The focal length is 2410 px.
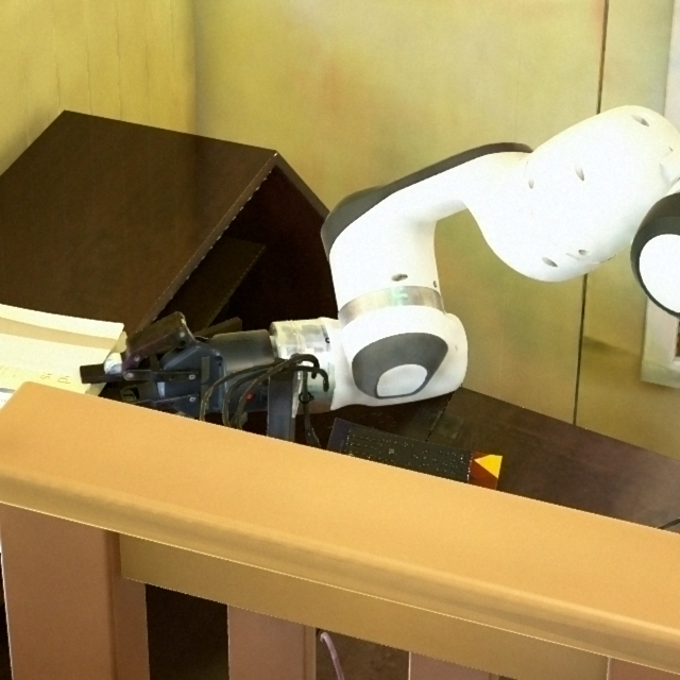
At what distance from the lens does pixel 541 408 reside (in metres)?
3.36

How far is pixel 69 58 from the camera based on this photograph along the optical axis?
2878 mm

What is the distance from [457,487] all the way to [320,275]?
6.055 feet

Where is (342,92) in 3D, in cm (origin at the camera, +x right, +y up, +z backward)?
(0.4, 32.9, -321.2)

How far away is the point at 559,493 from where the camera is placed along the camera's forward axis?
2.69m

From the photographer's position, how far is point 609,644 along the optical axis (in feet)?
3.00

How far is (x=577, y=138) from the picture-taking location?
193.5cm

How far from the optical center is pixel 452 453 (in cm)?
263.2

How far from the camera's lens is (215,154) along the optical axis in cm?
275.5

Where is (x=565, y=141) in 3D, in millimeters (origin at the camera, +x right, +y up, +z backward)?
(182, 160, -1946)

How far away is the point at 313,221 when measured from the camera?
277.5 centimetres

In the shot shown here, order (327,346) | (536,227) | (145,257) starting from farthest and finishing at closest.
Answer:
(145,257)
(327,346)
(536,227)

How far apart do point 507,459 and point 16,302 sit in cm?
59.9

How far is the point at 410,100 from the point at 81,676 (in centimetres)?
218.4

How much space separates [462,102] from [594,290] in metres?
0.31

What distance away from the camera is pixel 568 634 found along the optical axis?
0.92m

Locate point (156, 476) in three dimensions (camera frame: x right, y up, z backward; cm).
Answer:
(-7.4, -5.5, -97.8)

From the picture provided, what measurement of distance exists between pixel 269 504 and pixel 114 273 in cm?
159.6

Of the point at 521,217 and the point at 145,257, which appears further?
the point at 145,257

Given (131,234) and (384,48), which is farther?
(384,48)

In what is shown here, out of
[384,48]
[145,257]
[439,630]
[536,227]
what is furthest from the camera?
[384,48]

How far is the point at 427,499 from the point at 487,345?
2.38 metres

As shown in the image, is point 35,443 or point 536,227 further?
point 536,227
